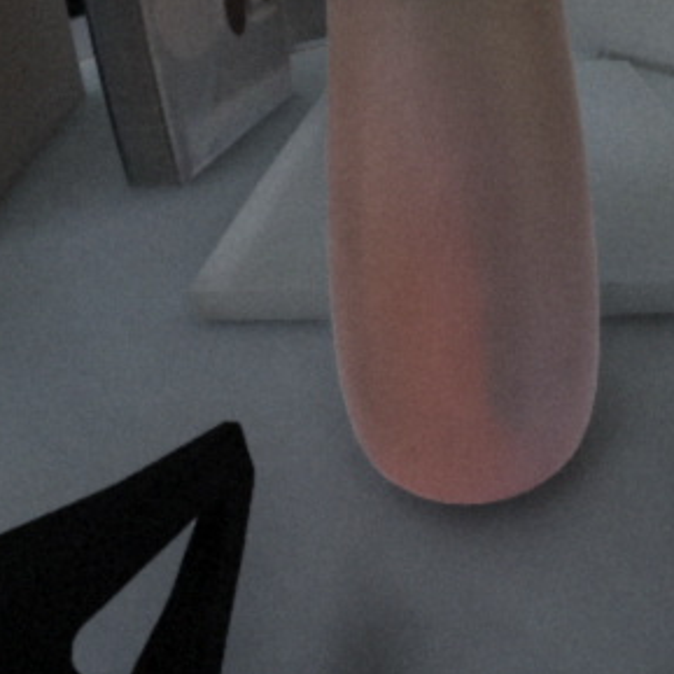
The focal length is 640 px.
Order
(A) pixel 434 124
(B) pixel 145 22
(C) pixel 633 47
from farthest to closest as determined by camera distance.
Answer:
1. (C) pixel 633 47
2. (B) pixel 145 22
3. (A) pixel 434 124

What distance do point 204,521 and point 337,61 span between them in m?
0.08

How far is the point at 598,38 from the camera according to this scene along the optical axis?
45.4 cm

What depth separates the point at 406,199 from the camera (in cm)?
10.7

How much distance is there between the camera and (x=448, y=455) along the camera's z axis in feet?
0.45

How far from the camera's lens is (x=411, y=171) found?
0.342 ft

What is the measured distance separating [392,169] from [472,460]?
2.63 inches

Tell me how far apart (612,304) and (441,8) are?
14.1cm

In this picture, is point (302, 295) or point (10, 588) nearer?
point (10, 588)

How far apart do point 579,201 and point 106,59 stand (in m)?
0.29

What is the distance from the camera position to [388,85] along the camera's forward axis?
0.324ft

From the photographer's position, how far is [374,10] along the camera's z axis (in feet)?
0.31

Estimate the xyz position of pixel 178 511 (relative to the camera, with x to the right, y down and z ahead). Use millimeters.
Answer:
(-25, 26, 94)

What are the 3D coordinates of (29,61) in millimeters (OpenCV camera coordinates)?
(-252, -207, 440)

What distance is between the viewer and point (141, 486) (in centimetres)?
8.9

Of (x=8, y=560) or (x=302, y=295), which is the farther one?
(x=302, y=295)

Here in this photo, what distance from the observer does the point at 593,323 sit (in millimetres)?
133
